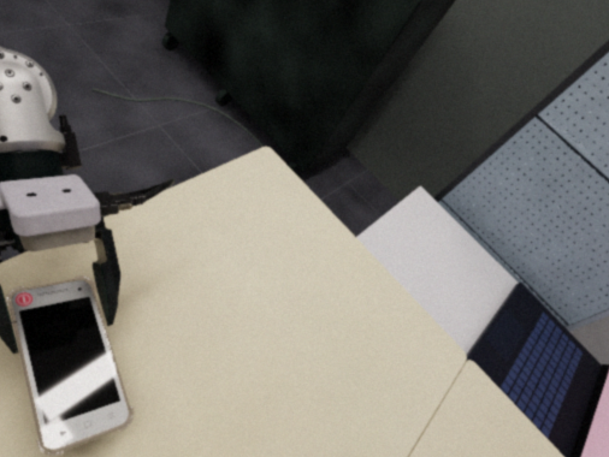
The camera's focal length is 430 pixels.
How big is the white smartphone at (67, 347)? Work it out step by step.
Physical size ≈ 12.6 cm
Opposite edges: (53, 282), (88, 441)
Apparent size = √((88 - 53)² + (441 - 282)²) = 163 px
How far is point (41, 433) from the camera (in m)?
0.292
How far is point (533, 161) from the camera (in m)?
0.858
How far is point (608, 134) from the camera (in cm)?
76.1
